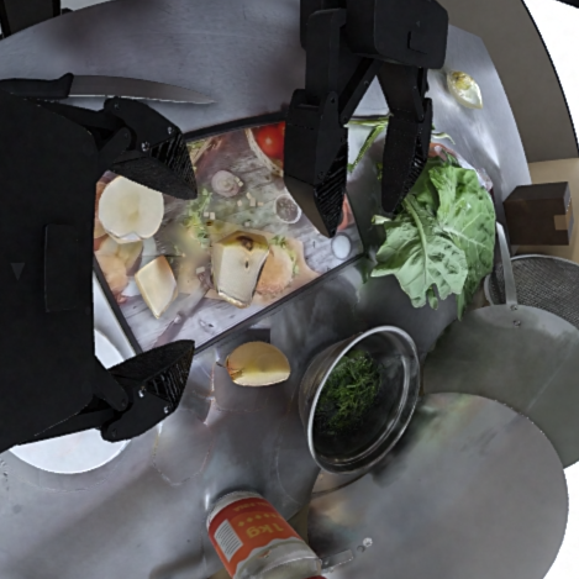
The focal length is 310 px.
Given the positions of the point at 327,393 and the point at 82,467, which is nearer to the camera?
the point at 82,467

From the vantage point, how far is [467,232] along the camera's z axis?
40.5cm

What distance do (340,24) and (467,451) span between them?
0.474 metres

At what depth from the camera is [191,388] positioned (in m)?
0.305

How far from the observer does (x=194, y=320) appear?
11.68 inches

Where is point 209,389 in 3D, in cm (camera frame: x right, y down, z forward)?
(-8.7, 10.7, 31.5)

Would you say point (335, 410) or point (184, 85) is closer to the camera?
point (184, 85)

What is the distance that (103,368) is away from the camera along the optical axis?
0.314ft

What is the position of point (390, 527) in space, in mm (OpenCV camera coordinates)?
(125, 294, 291)

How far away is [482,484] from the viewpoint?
11.52 inches

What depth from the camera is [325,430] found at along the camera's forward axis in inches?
13.87

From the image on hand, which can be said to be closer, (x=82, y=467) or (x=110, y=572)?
(x=82, y=467)

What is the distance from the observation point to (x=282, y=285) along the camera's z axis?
34.7 centimetres

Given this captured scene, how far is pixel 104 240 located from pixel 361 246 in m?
0.309

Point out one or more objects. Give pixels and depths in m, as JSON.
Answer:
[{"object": "green leaf", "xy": [422, 266], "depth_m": 0.347}, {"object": "clear container", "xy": [249, 556], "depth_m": 0.229}, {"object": "round grey metal pan", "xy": [569, 382], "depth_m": 0.352}]

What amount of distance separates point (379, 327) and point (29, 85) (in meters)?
0.445

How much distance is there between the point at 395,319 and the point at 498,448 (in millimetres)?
256

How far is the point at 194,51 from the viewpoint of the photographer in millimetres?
276
